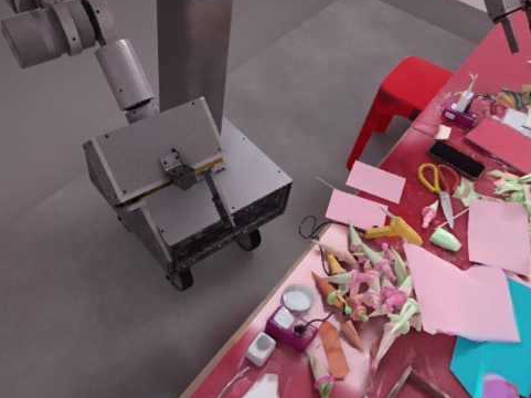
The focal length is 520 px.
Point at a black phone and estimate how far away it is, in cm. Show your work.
Pixel: (464, 168)
Opposite edges: (431, 146), (481, 174)
Apparent span = sqrt((481 - 431)^2 + (174 - 146)^2) = 57 px
True span: about 16.4 cm
Depth = focal length * true span / apparent span = 520 * 16.4 / 57 = 149.6 cm
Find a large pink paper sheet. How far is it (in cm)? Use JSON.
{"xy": [443, 293], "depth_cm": 113.7}
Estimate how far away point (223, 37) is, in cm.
138.7
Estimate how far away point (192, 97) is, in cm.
146.7
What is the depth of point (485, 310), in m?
1.17
